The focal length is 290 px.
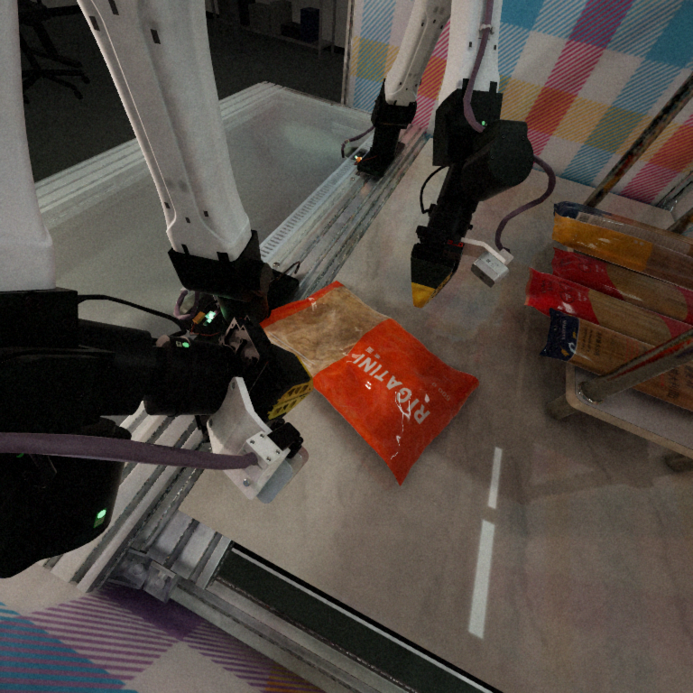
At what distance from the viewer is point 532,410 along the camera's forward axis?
406 mm

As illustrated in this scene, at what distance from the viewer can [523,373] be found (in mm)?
439

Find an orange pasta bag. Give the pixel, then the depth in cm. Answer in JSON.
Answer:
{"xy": [363, 351], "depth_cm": 37.0}

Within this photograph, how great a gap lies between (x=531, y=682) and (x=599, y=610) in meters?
0.103

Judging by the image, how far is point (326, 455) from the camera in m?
0.343

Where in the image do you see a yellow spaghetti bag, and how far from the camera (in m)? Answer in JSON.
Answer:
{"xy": [597, 242], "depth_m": 0.488}

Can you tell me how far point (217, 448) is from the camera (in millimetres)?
207

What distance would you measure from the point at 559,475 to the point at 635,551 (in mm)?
97

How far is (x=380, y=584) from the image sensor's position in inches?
11.10

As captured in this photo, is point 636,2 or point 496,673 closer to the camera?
point 496,673

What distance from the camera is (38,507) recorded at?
0.467 feet

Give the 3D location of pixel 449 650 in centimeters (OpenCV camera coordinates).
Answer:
(9.5, 27.8, 26.1)

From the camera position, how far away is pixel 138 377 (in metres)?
0.170

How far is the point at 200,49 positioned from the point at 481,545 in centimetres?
48.5

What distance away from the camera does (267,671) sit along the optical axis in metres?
0.281

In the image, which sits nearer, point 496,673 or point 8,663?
point 8,663

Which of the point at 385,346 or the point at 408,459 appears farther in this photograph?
the point at 385,346

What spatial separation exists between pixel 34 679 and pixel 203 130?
1.126ft

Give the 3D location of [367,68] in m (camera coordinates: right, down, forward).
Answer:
(0.065, -0.854, 0.876)
